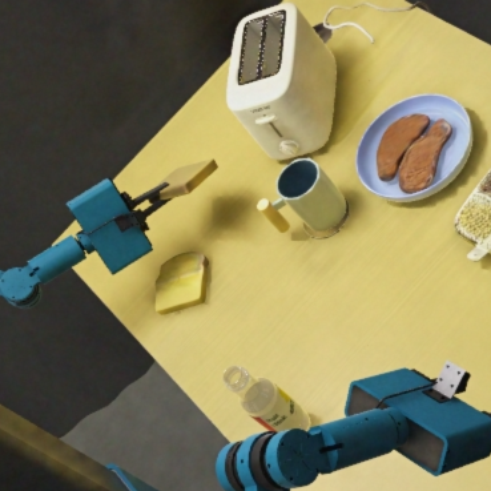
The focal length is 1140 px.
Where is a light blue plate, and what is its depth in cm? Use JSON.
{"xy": [462, 125], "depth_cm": 191.0}
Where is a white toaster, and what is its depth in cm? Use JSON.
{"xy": [302, 80], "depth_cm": 195.9}
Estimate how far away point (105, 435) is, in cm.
298.2
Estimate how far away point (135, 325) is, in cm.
205.7
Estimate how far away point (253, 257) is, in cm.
199.9
